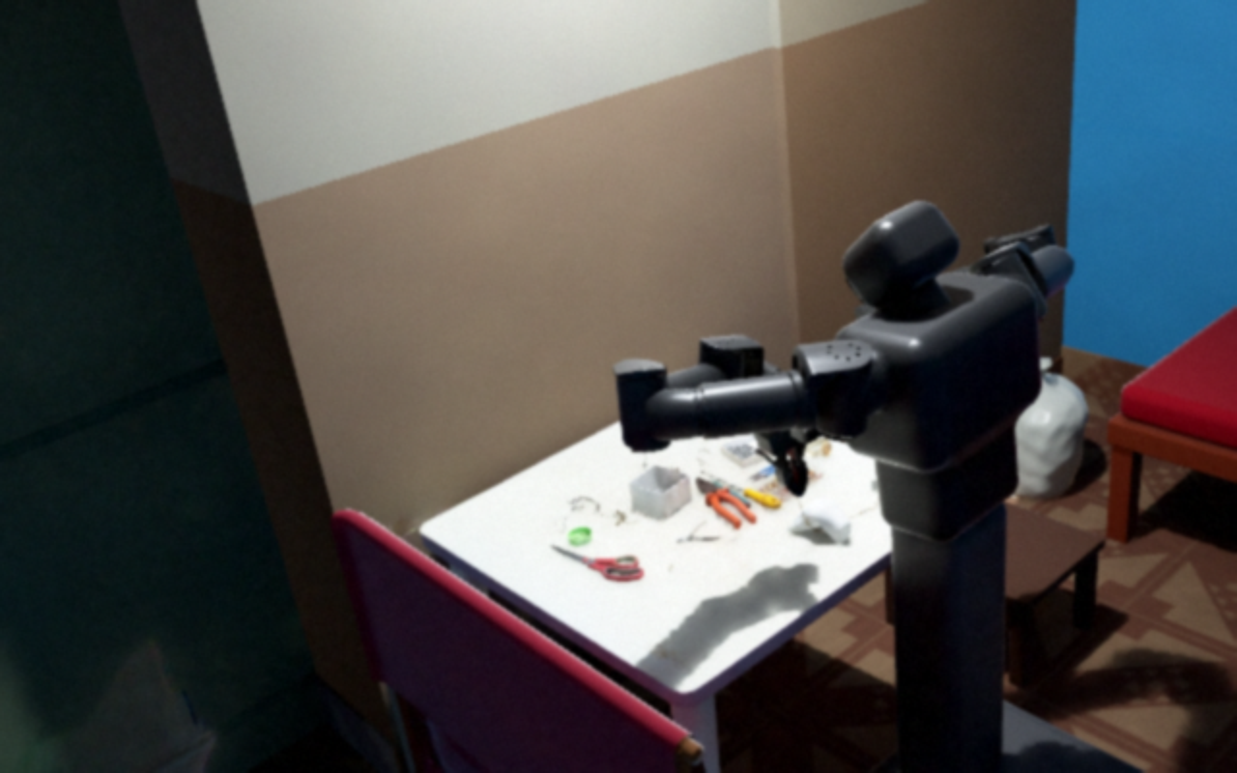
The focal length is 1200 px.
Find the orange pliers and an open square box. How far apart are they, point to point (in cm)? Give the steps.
Orange pliers: at (721, 495), depth: about 245.4 cm
Open square box: at (681, 491), depth: about 245.1 cm
Gap across the image: about 8.4 cm
Depth gap = 245.4 - 245.1 = 0.3 cm
Distance = sqrt(gap across the image^2 + depth gap^2) = sqrt(8.4^2 + 0.3^2) = 8.4 cm
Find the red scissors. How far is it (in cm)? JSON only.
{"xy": [613, 567], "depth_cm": 228.6}
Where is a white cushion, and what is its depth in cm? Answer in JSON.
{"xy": [816, 516], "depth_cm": 227.2}
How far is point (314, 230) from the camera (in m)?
2.233
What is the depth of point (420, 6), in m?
2.246
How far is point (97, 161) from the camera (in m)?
2.314
